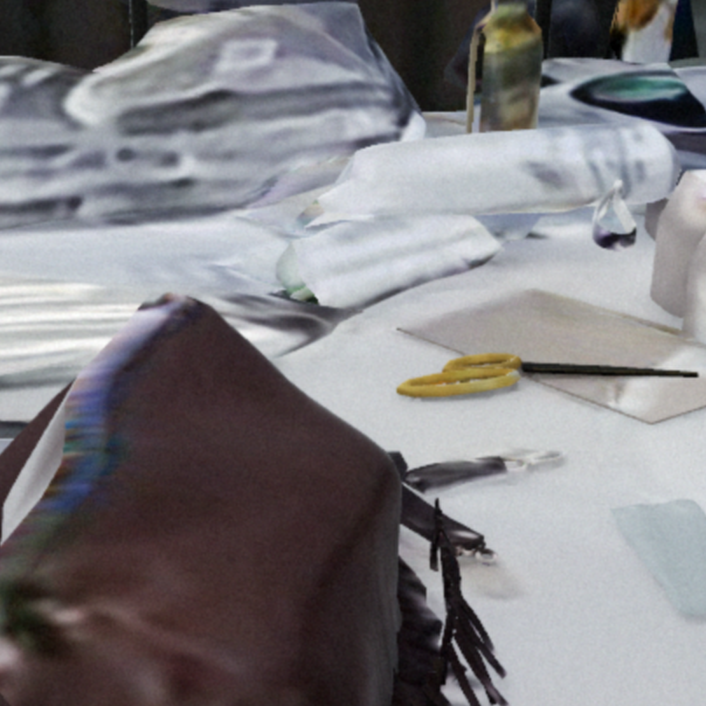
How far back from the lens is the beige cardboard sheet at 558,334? About 1.42 m.
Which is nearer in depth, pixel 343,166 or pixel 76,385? Pixel 76,385 is nearer.
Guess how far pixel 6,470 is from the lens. 1.06 m or so.
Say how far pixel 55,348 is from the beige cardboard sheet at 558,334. Roughly 0.45 m in a straight line.
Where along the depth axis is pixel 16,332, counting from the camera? Its depth is about 1.34 m.
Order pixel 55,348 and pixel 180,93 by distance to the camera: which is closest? Looks like pixel 55,348.
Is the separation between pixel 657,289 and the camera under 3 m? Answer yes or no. Yes.
